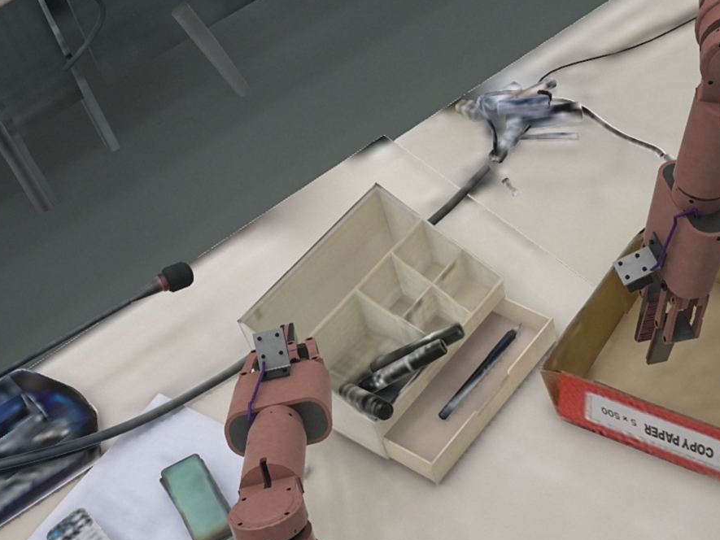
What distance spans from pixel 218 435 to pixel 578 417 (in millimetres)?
373

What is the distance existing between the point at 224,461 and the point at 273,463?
0.344 metres

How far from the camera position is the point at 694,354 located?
1194 millimetres

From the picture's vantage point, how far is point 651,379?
3.887 feet

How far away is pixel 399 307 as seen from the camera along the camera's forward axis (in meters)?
1.275

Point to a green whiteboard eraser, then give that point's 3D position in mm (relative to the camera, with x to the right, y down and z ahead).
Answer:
[187,477], at (-169, 204, 1182)

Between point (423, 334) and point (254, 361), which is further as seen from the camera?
point (423, 334)

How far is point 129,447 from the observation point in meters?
1.265

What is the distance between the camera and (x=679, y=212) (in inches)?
37.73

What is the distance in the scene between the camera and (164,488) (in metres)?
1.189

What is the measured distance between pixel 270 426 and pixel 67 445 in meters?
0.374

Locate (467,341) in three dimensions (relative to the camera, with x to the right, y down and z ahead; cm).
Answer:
(11.4, 7.5, 126.6)

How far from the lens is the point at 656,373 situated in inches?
46.77

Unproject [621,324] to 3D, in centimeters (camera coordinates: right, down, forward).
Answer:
(27.3, 5.7, 124.0)

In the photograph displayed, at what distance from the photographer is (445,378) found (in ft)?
4.060

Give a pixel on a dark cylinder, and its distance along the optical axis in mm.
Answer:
(373, 381), 1186 mm

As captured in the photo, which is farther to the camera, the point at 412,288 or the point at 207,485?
the point at 412,288

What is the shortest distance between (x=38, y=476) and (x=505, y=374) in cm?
49.4
